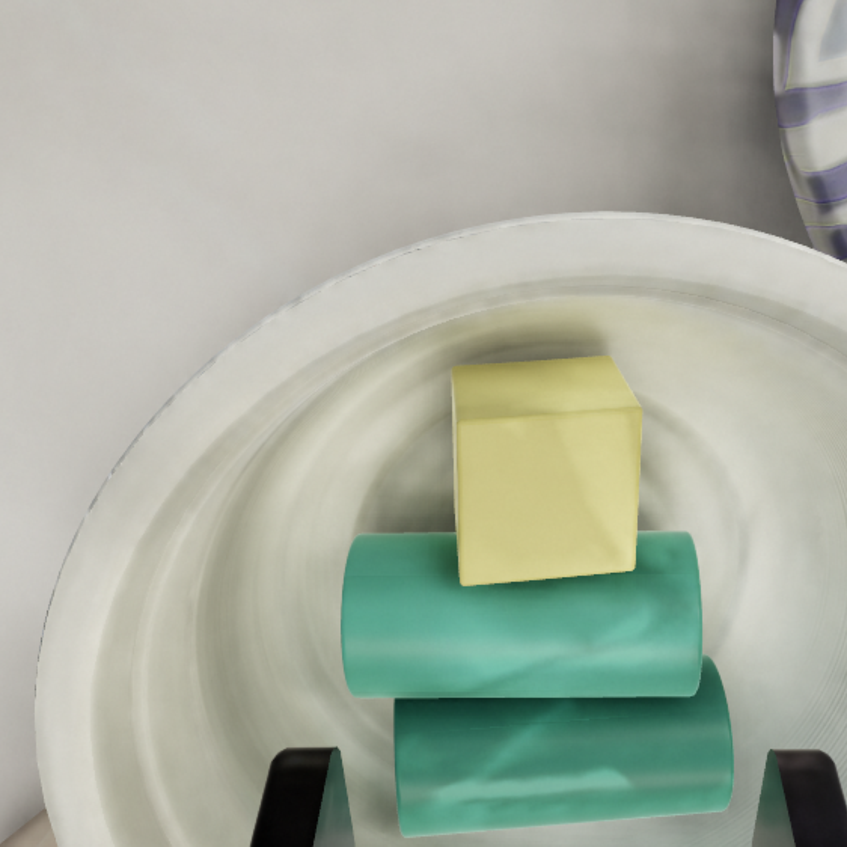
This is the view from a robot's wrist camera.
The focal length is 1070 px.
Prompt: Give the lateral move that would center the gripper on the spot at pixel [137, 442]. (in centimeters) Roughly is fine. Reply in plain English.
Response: Maybe 5 centimeters left.

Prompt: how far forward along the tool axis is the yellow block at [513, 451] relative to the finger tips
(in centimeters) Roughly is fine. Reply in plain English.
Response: 5 centimeters in the pointing direction.

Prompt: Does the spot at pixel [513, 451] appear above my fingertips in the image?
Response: Yes.

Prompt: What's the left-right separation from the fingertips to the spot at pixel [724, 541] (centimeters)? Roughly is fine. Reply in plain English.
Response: It's 4 centimeters right.

